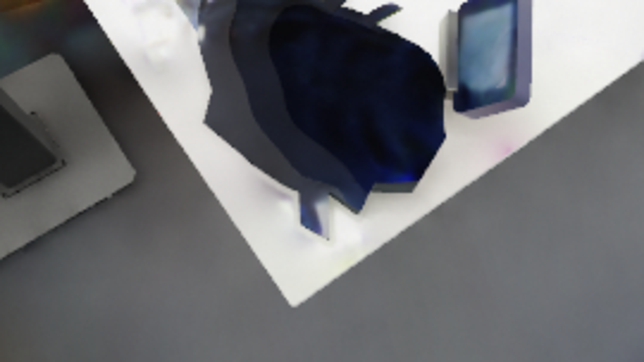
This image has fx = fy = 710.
<question>Which is further off, the surface at 34,179 or the control panel @ 478,77?</question>
<answer>The surface at 34,179.</answer>
<question>Say the depth of the surface at 583,279.</question>
<answer>221 cm.</answer>
<question>From the surface at 533,125, how far is the control panel @ 478,77?</question>
<answer>16 cm.</answer>
